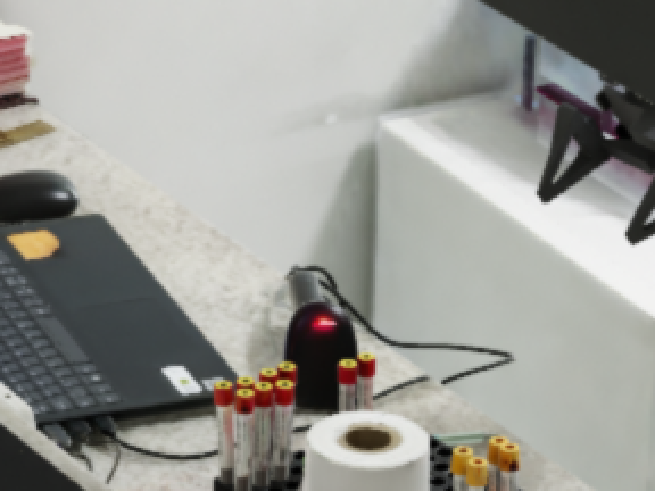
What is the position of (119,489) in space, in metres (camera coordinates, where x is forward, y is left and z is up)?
(4.240, 0.165, -0.194)

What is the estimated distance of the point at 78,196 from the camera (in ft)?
15.438

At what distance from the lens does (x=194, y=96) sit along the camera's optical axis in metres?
5.159

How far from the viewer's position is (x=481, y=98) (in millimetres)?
5331

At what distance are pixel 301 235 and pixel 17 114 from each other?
1.581ft

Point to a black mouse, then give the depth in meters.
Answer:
(30,189), 4.683 meters

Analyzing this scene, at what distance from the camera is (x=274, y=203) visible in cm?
525.6

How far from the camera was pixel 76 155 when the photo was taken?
4.817 metres

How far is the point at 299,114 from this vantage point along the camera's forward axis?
522.9 cm

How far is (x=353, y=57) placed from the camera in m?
5.234

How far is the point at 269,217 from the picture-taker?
17.256ft

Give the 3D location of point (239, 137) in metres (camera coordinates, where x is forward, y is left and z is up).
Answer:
(5.205, 0.085, 0.105)

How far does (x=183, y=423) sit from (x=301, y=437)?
98mm
